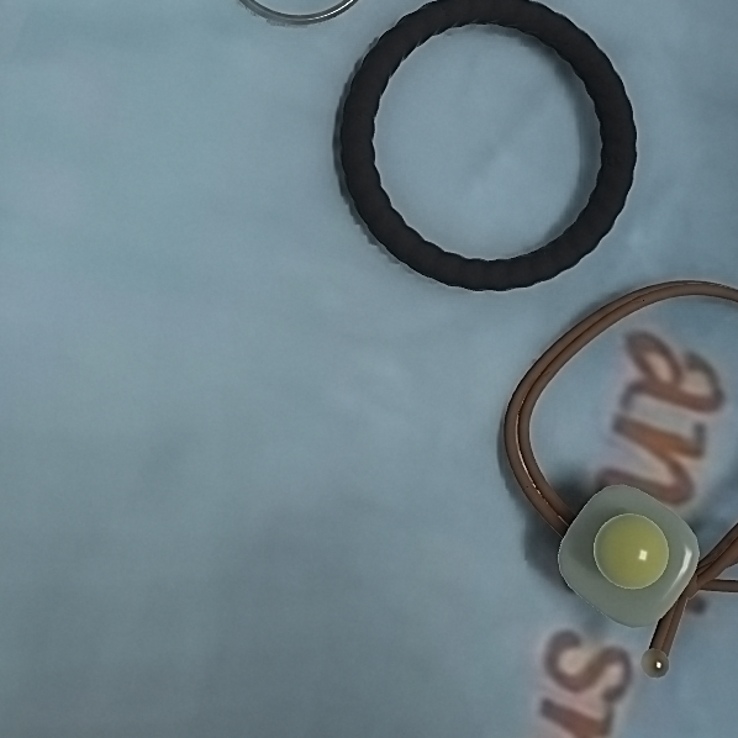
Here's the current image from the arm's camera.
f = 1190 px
(1) Find which of the brown hair tie at (x=623, y=557) and the surface at (x=662, y=131) lies farther from the camera.
Solution: surface at (x=662, y=131)
(2) From where this photo was taken, how far away is the black hair tie at (x=407, y=248) in m? Digits only.
Solution: 0.211
(3) dist the surface at (x=375, y=431) to the black hair tie at (x=407, y=248) in m? Digits only.
Solution: 0.034
(4) camera to the surface at (x=77, y=726) distance pls
(in m) Digits only.
Solution: 0.213
(5) How far is the surface at (x=215, y=263) from me, looking through this camera in m? Digits only.
Solution: 0.215
